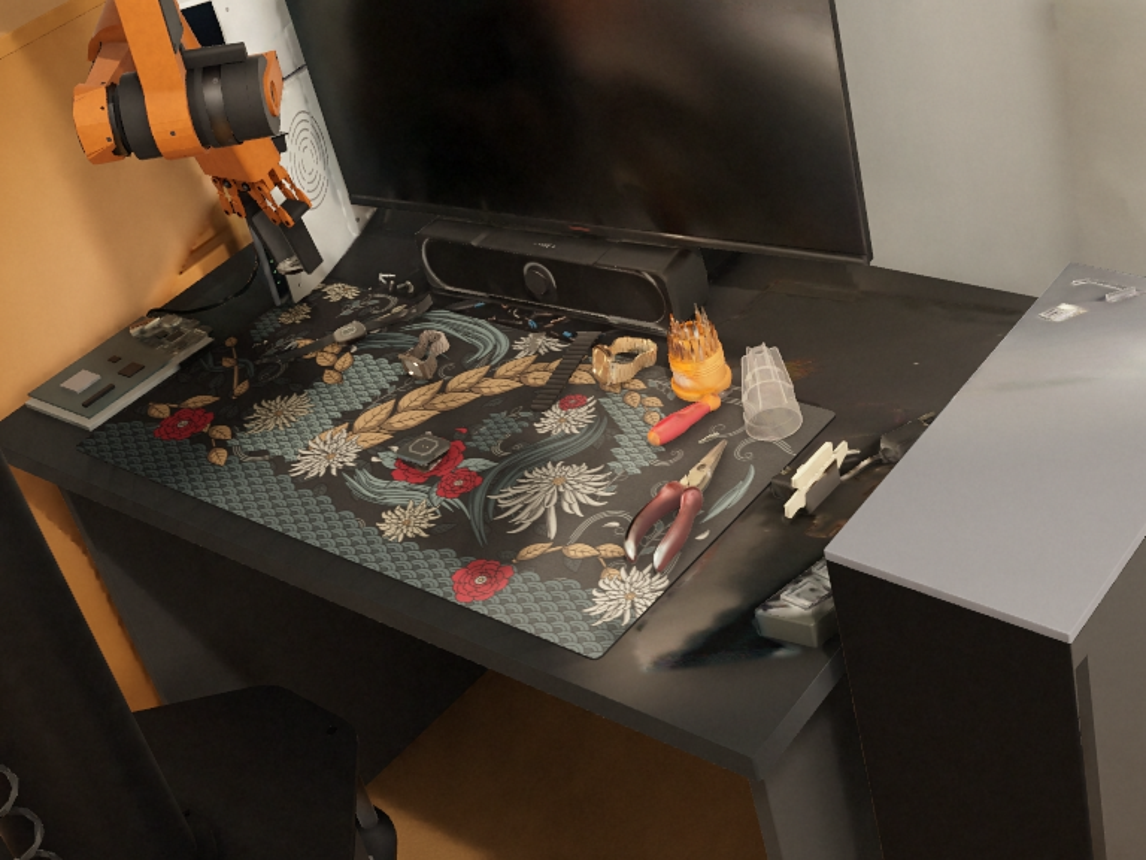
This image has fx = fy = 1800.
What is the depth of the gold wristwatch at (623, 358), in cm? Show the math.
Physical size: about 6.7 cm
Endpoints: (592, 370), (656, 347)
Size in pixels = sqrt((656 - 592)^2 + (370 - 347)^2) = 68 px
Distance from the camera = focal length * physical size / size in pixels = 1800 * 6.7 / 68 = 177.4 cm
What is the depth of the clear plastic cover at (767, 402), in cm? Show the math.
Physical size: about 8.3 cm
Endpoints: (752, 348), (778, 438)
Size in pixels = sqrt((778 - 752)^2 + (438 - 348)^2) = 94 px
Distance from the camera = focal length * physical size / size in pixels = 1800 * 8.3 / 94 = 158.9 cm
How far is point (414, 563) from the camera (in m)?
1.539
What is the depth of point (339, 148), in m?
1.927
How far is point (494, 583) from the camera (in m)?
1.492
